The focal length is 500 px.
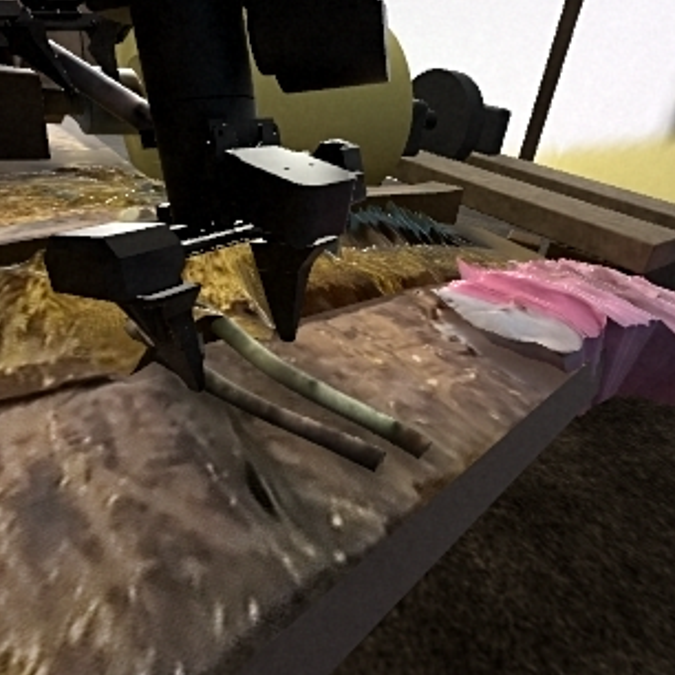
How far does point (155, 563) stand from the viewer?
0.22 meters

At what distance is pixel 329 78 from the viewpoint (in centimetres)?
24.6

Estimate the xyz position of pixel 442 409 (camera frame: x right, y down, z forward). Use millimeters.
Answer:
(71, 47, 342)

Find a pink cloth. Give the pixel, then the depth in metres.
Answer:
(570, 325), 0.396 metres

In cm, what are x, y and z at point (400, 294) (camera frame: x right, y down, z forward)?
(6.2, -4.5, 49.1)

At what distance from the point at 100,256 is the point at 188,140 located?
8.1cm

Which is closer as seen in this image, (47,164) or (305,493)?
(305,493)

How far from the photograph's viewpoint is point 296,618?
206 mm

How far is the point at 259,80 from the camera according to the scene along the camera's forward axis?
0.70 metres

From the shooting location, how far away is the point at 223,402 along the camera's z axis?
0.31 m

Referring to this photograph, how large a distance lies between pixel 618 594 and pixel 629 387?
0.26m

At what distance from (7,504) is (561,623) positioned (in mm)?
584

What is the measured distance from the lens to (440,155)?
1.17 metres

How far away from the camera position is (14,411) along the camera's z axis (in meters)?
0.28

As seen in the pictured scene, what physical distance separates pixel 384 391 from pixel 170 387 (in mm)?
141

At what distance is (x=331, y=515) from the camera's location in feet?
0.83

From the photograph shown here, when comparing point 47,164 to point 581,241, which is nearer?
point 47,164
